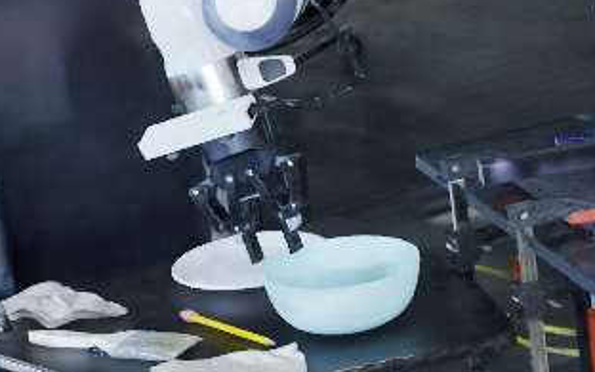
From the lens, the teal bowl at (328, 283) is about 2.8 meters away.
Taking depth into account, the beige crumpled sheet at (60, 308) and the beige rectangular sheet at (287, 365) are 0.3 meters apart.
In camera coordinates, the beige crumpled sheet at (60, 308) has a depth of 2.9 meters.
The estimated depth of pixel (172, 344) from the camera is 2.8 meters.
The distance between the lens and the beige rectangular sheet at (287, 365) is 2.7 meters.
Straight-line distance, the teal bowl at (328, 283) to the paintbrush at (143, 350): 0.2 meters.
